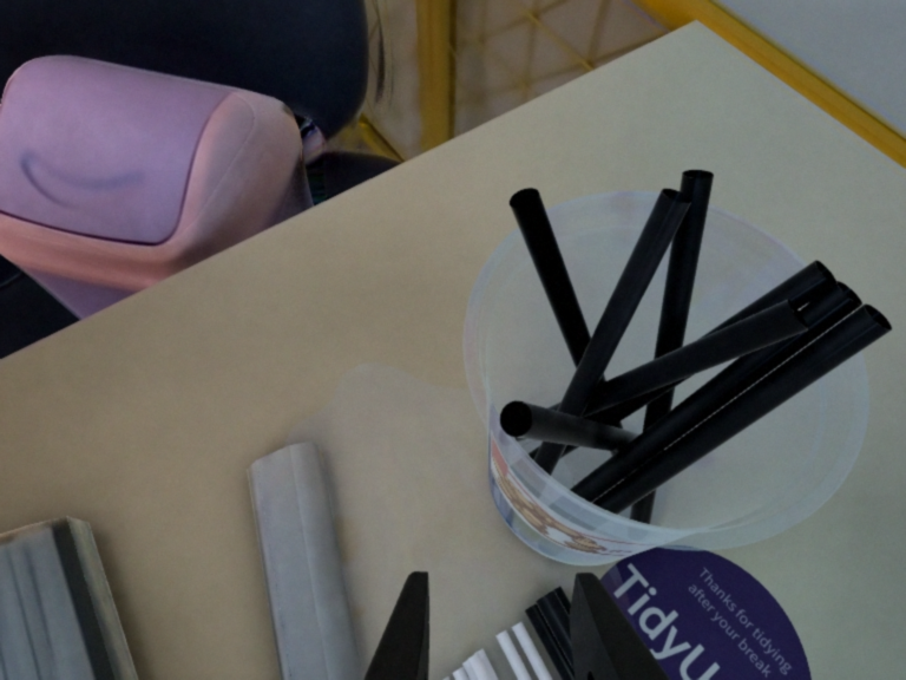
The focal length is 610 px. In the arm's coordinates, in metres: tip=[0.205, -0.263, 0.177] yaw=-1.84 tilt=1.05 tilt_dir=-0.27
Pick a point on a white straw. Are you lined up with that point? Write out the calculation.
White straw: at (523, 673)
Spot straight below the gripper: (465, 645)
Error right in the picture ≈ 0.028 m
Error up in the picture ≈ -0.013 m
Picture right, in the arm's axes = (cos(yaw), sin(yaw)) = (cos(-1.84), sin(-1.84)) = (-0.266, -0.964)
Picture up, in the arm's axes = (-sin(yaw), cos(yaw)) = (0.964, -0.266)
Move = error right · picture right + error up · picture up = 0.028 · (-0.266, -0.964) + (-0.013) · (0.964, -0.266) = (-0.020, -0.024) m
New position = tip + move = (0.205, -0.263) + (-0.020, -0.024) = (0.185, -0.287) m
Length of the move = √((-0.020)² + (-0.024)²) = 0.031 m
Lined up (within 0.02 m)? 0.031 ≥ 0.02, so no
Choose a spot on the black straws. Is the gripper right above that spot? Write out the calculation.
Black straws: at (513, 414)
Spot straight below the gripper: (465, 645)
Error right in the picture ≈ 0.012 m
Error up in the picture ≈ 0.062 m
Picture right, in the arm's axes = (cos(yaw), sin(yaw)) = (cos(-1.84), sin(-1.84)) = (-0.266, -0.964)
Picture up, in the arm's axes = (-sin(yaw), cos(yaw)) = (0.964, -0.266)
Move = error right · picture right + error up · picture up = 0.012 · (-0.266, -0.964) + 0.062 · (0.964, -0.266) = (0.057, -0.028) m
New position = tip + move = (0.205, -0.263) + (0.057, -0.028) = (0.262, -0.291) m
Length of the move = √(0.057² + (-0.028)²) = 0.064 m
Lined up (within 0.02 m)? 0.064 ≥ 0.02, so no
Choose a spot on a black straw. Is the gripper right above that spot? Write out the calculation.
Black straw: at (702, 443)
Spot straight below the gripper: (465, 645)
Error right in the picture ≈ 0.095 m
Error up in the picture ≈ 0.071 m
Picture right, in the arm's axes = (cos(yaw), sin(yaw)) = (cos(-1.84), sin(-1.84)) = (-0.266, -0.964)
Picture up, in the arm's axes = (-sin(yaw), cos(yaw)) = (0.964, -0.266)
Move = error right · picture right + error up · picture up = 0.095 · (-0.266, -0.964) + 0.071 · (0.964, -0.266) = (0.043, -0.110) m
New position = tip + move = (0.205, -0.263) + (0.043, -0.110) = (0.248, -0.373) m
Length of the move = √(0.043² + (-0.110)²) = 0.118 m
Lined up (within 0.02 m)? 0.118 ≥ 0.02, so no
